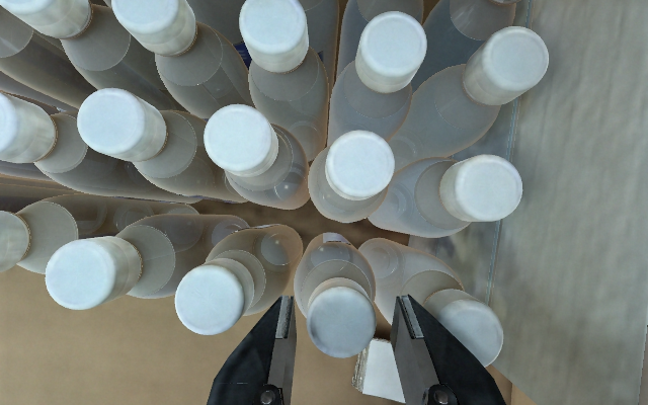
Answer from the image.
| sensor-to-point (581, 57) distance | 0.128 m |
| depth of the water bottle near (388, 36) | 0.125 m |
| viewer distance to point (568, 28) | 0.139 m |
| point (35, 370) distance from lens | 0.314 m |
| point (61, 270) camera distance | 0.120 m |
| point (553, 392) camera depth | 0.112 m |
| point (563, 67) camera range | 0.137 m |
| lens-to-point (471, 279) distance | 0.184 m |
